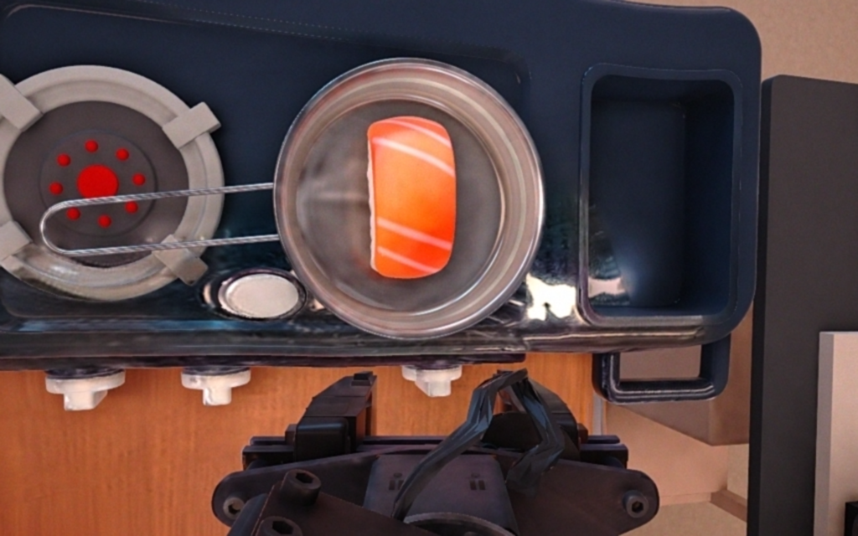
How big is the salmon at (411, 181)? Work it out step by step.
Physical size ≈ 5.8 cm
Endpoints: (411, 116), (411, 277)
Size in the image = 277 - 116 = 161 px
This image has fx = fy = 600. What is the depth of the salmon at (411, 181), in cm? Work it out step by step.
Depth = focal length · physical size / size in the image = 600 · 5.8 / 161 = 21.6 cm
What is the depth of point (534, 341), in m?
0.26
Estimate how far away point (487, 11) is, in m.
0.25
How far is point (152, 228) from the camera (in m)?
0.21
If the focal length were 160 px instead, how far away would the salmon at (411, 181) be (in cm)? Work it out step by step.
Depth = focal length · physical size / size in the image = 160 · 5.8 / 161 = 5.8 cm
